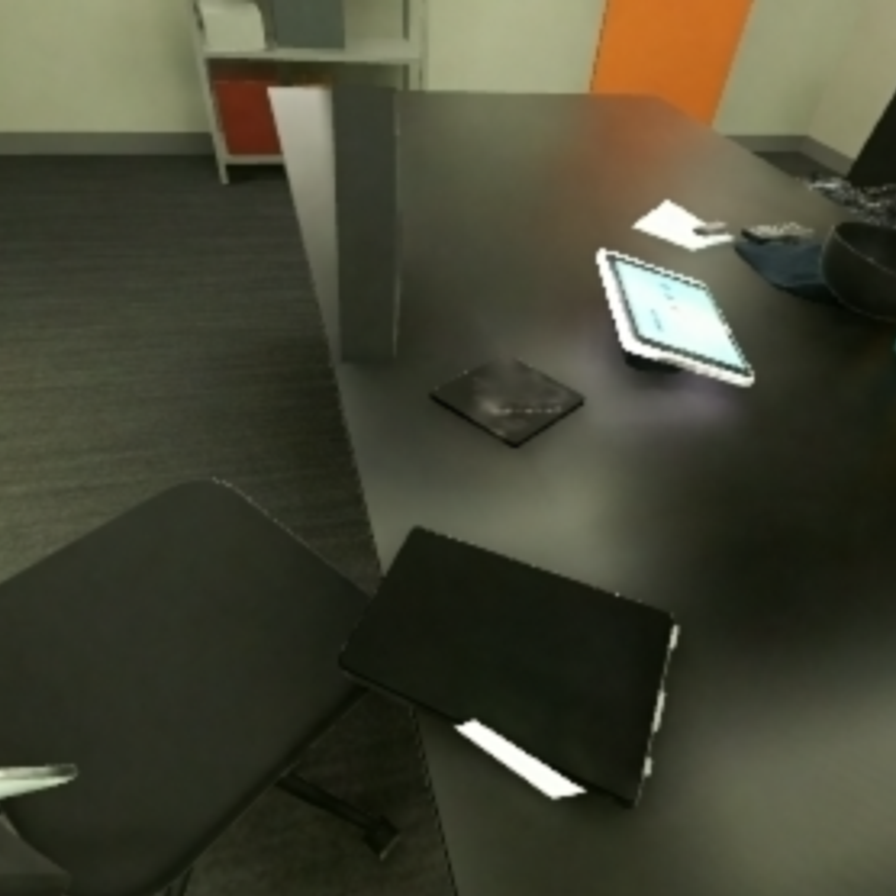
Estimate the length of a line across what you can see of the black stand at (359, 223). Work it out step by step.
True span: about 8.0 cm
Opposite edges: (335, 224), (402, 222)
Span in the image = sqrt((402 - 335)^2 + (224 - 222)^2) = 67 px
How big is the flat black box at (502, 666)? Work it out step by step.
True span: about 25.0 cm
Opposite edges: (361, 616), (656, 721)
Span in the image = sqrt((656 - 361)^2 + (721 - 616)^2) = 313 px
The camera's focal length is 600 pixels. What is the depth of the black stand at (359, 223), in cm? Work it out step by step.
Distance from the camera = focal length * true span / span in the image = 600 * 8.0 / 67 = 71.6 cm
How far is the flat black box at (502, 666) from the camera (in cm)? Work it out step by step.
Distance from the camera = focal length * true span / span in the image = 600 * 25.0 / 313 = 47.9 cm
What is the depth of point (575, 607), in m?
0.533
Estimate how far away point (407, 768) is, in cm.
116.0
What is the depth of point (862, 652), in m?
0.553
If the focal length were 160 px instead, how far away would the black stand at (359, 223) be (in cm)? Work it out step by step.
Distance from the camera = focal length * true span / span in the image = 160 * 8.0 / 67 = 19.1 cm
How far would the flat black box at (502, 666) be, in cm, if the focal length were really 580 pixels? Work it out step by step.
Distance from the camera = focal length * true span / span in the image = 580 * 25.0 / 313 = 46.3 cm
